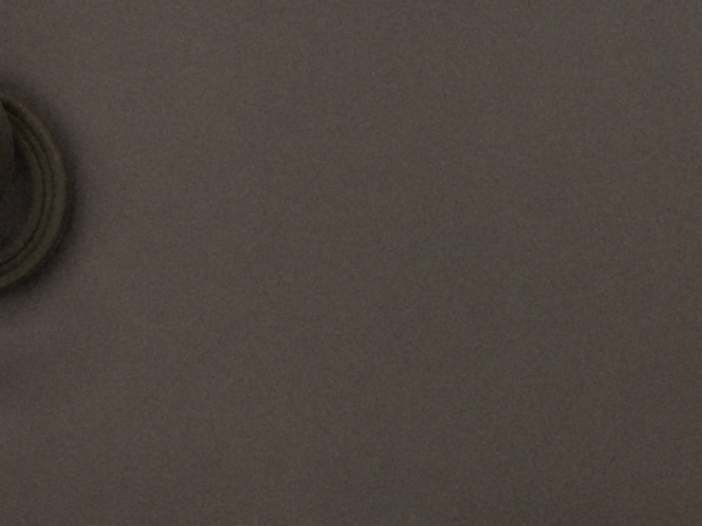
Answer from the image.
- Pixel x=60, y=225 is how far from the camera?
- 13in
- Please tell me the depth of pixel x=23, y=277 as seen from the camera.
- 13in
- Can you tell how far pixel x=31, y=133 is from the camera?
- 13in
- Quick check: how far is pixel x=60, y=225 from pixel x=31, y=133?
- 1in
